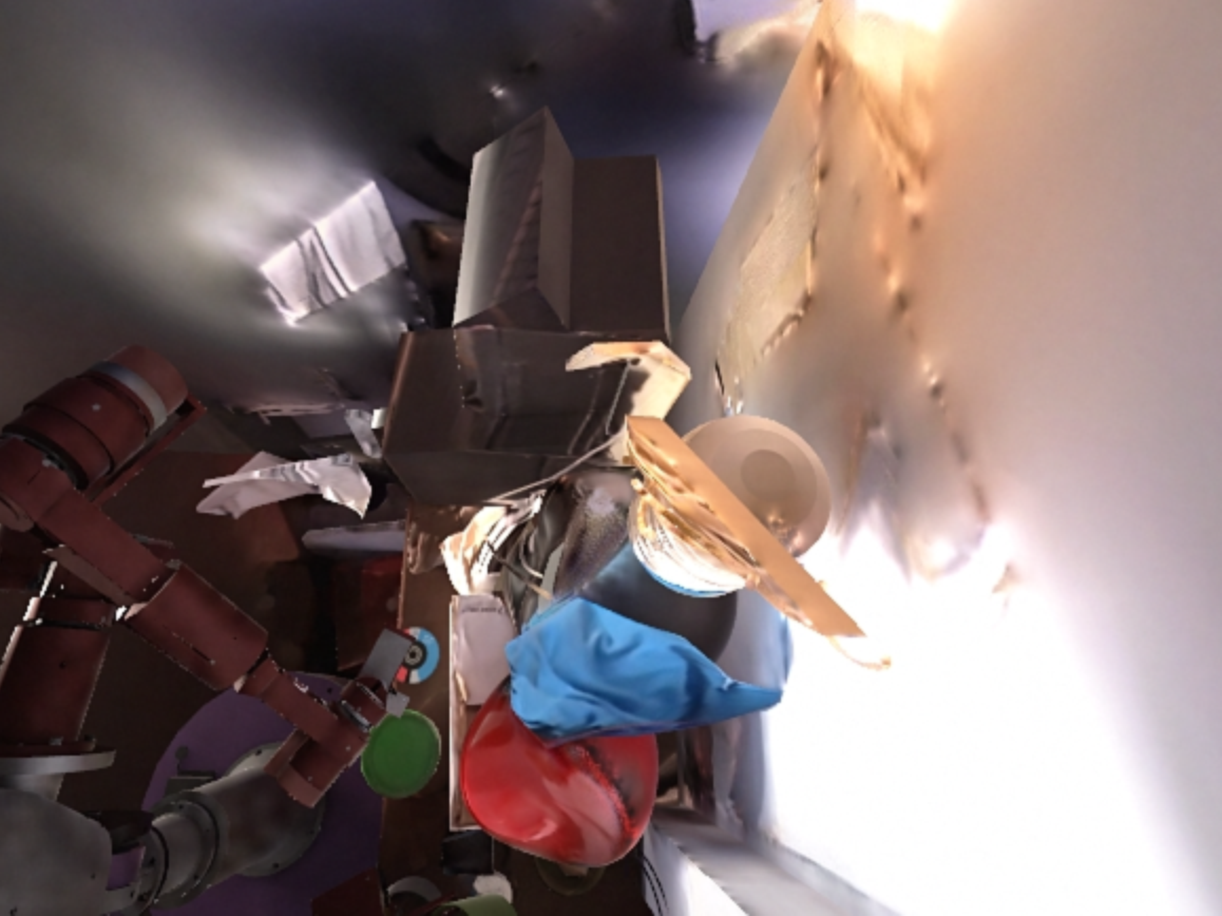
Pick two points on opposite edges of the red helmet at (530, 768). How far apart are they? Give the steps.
Real size ≈ 24.1 cm
Endpoints: (464, 740), (649, 819)
Size in pixels = √((649 - 464)² + (819 - 740)²) = 201 px
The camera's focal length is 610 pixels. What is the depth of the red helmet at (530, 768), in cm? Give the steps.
Distance from the camera = focal length · real size / size in pixels = 610 · 24.1 / 201 = 73.1 cm
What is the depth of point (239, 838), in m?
1.049
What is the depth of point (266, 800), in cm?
117.9
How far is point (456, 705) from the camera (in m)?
0.901
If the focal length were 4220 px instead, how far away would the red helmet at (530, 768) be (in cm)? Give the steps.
Distance from the camera = focal length · real size / size in pixels = 4220 · 24.1 / 201 = 506.0 cm
